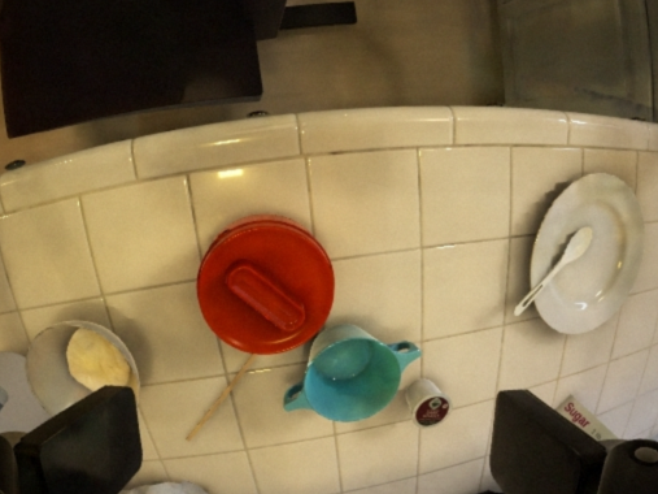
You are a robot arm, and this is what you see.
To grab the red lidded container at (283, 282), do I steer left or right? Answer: left
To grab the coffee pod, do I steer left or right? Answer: right
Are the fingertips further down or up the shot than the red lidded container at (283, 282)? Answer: down
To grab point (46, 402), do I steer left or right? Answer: left
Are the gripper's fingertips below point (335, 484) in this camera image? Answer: no
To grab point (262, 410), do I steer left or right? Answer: left
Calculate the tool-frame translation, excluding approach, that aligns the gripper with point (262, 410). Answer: left by 0.075 m and down by 0.139 m
